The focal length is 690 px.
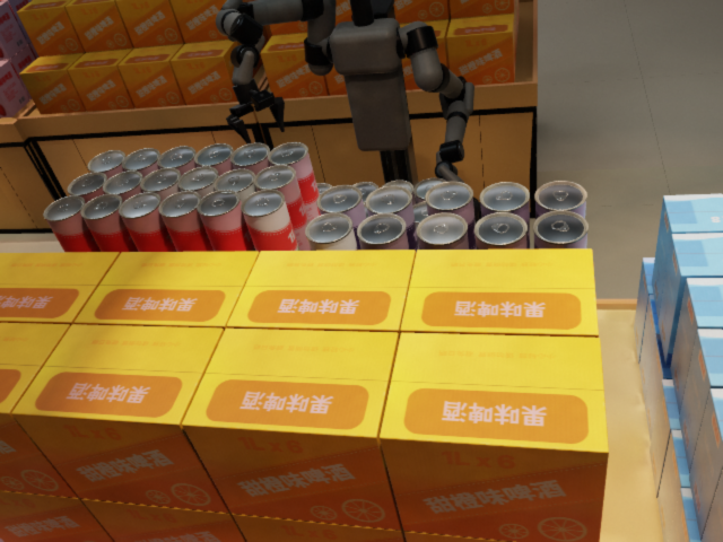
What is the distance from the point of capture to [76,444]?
969mm

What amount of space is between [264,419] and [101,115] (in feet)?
8.929

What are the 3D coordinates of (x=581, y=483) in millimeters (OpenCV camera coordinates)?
(253, 245, 797)

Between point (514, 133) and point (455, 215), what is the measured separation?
6.235 feet

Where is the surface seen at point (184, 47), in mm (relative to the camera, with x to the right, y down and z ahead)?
(-788, -994, 3082)

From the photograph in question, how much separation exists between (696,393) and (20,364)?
104.0cm

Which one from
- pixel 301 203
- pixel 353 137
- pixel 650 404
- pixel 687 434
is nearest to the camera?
pixel 687 434

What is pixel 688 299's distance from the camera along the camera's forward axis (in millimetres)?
1162

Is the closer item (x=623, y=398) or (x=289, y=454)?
(x=289, y=454)

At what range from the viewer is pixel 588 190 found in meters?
3.235

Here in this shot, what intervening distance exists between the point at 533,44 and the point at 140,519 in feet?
8.388

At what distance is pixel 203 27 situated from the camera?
10.013 feet

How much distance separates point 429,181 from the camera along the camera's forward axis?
1585 millimetres

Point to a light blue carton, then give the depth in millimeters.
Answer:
(702, 259), 1205 millimeters

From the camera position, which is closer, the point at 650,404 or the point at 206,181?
the point at 206,181

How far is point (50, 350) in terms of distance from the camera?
1.030m

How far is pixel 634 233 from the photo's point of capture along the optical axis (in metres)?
2.957

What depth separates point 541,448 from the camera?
767mm
